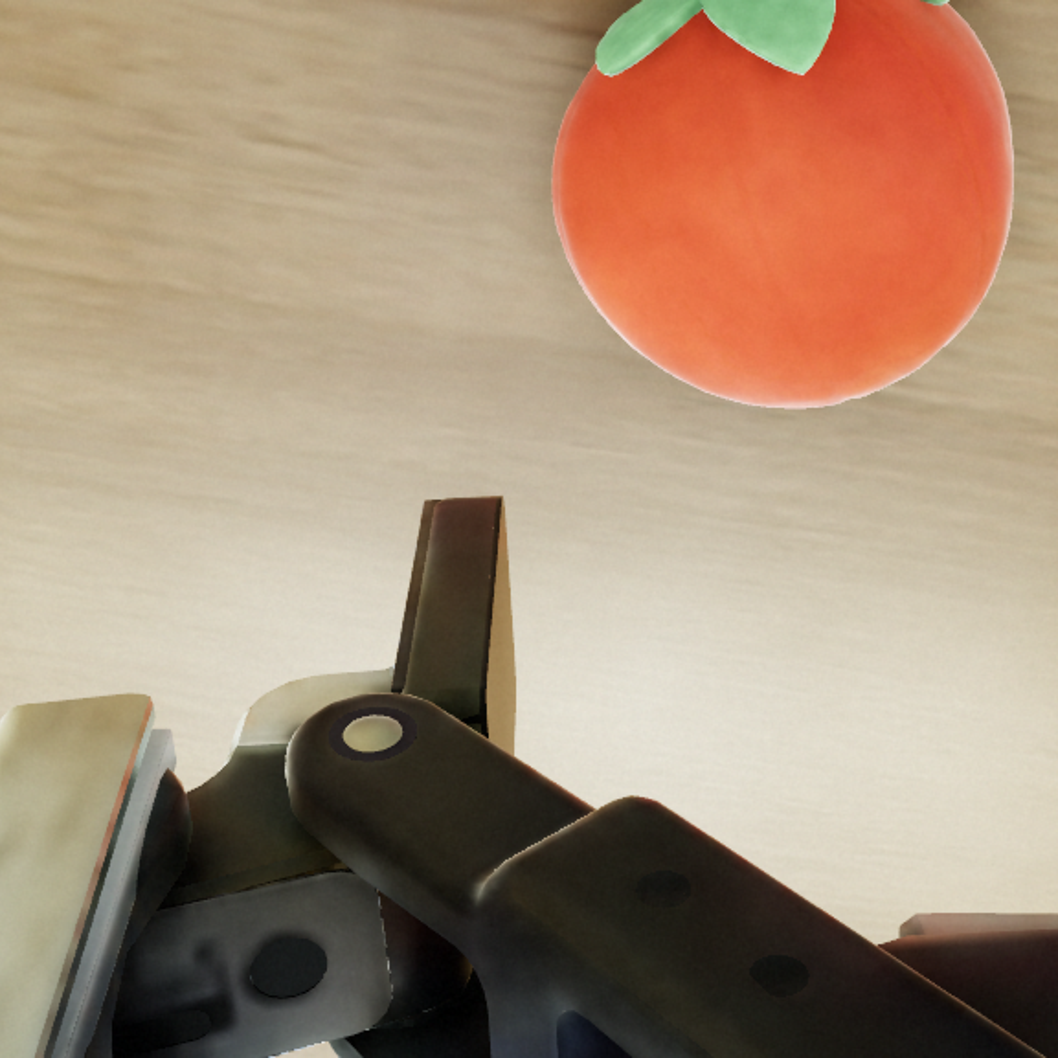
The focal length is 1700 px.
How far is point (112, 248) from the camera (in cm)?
23.2
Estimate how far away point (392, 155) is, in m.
0.23
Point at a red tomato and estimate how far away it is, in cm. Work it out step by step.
Position in the image: (724, 225)
Edge pixels: (552, 203), (1011, 203)
Size in pixels = 1011 - 552 = 459 px
True size ≈ 5.1 cm
Distance = focal length * true size / size in pixels = 1700 * 5.1 / 459 = 18.9 cm
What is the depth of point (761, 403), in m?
0.20
